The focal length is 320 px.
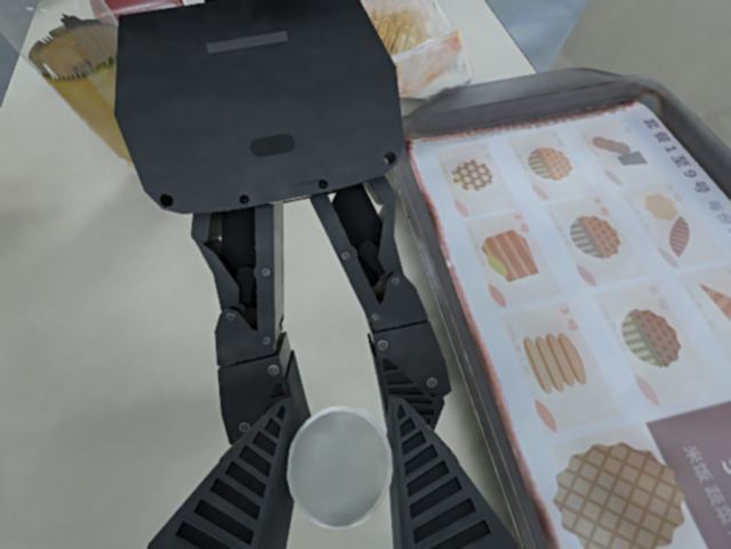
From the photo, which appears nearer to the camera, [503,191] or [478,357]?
[478,357]

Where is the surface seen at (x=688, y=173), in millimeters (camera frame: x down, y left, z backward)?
(-92, -293, -294)

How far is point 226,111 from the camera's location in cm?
9.2

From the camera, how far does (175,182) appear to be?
95 mm

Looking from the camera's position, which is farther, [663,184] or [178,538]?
[663,184]

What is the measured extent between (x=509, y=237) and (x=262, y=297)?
0.717 ft

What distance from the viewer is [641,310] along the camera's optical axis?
236 mm

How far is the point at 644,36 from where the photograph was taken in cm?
47.6

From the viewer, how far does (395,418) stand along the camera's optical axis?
9.5 cm

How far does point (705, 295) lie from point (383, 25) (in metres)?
0.376

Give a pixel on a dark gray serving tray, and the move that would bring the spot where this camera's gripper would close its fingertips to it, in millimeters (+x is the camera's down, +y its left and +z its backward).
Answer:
[599,88], offset (-236, -243, -217)

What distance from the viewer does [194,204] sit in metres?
0.097

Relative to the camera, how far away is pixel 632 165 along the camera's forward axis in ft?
0.979

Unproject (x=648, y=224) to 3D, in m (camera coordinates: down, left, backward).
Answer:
(-0.041, -0.236, -0.269)

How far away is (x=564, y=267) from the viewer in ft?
0.828

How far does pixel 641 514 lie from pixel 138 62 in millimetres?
312

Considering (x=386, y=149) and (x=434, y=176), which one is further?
(x=434, y=176)

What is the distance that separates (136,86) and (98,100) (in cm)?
19.1
